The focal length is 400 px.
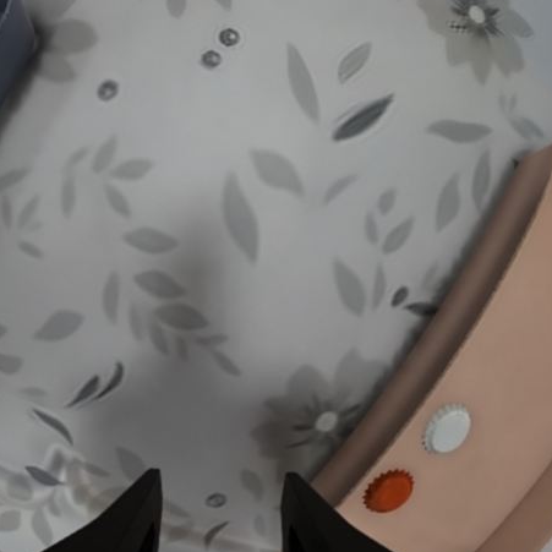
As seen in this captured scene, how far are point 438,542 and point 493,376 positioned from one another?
12.4cm

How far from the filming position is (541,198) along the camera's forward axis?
0.139 m

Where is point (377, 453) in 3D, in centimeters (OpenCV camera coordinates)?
(4.3, 7.0, 14.8)

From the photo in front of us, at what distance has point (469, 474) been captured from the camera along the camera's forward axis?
0.672ft

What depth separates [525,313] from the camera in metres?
0.192

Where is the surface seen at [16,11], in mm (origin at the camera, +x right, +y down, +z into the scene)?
(-90, -101, 103)

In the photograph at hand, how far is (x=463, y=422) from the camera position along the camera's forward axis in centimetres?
19.0

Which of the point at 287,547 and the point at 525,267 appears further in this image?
the point at 525,267

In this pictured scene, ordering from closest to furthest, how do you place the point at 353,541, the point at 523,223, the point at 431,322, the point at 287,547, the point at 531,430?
1. the point at 353,541
2. the point at 287,547
3. the point at 523,223
4. the point at 431,322
5. the point at 531,430

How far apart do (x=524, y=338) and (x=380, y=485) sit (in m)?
0.114

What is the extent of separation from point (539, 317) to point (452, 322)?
0.082 metres

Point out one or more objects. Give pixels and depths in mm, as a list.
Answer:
- orange bottle cap [386, 493]: 189 mm
- white bottle cap [437, 435]: 188 mm

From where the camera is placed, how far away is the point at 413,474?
0.196 metres

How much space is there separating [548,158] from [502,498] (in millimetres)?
216

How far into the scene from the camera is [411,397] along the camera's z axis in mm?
153

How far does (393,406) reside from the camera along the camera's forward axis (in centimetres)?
16.3

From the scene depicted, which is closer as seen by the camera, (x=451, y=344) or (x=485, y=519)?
(x=451, y=344)

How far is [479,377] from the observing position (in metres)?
0.193
